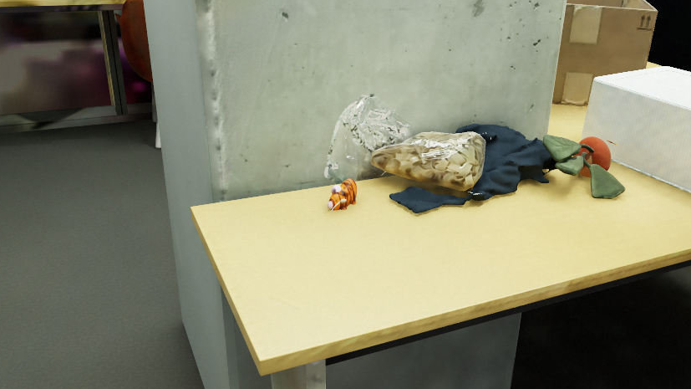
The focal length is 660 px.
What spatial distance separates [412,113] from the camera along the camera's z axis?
50.14 inches

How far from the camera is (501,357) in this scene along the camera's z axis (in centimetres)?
166.9

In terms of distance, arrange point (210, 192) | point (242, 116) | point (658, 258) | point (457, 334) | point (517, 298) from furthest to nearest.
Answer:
point (457, 334) > point (210, 192) > point (242, 116) > point (658, 258) > point (517, 298)

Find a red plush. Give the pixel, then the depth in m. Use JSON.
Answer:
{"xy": [590, 152], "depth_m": 1.269}

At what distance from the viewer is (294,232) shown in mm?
1081

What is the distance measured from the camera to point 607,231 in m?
1.085

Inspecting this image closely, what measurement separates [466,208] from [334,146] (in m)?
0.274

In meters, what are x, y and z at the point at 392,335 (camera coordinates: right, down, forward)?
(0.062, 0.183, 0.853)

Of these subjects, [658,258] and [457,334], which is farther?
[457,334]

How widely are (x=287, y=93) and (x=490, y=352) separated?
2.907 ft

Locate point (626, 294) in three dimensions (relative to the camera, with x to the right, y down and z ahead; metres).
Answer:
(0.999, 0.354, 2.253)

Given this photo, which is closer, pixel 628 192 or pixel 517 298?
pixel 517 298

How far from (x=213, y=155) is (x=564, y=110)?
99.0 centimetres

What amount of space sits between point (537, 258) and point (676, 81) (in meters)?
0.668

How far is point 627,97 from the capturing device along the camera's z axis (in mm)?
1319

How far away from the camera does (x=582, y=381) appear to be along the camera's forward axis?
1.844 m

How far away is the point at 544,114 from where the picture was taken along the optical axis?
4.593 feet

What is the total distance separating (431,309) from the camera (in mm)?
879
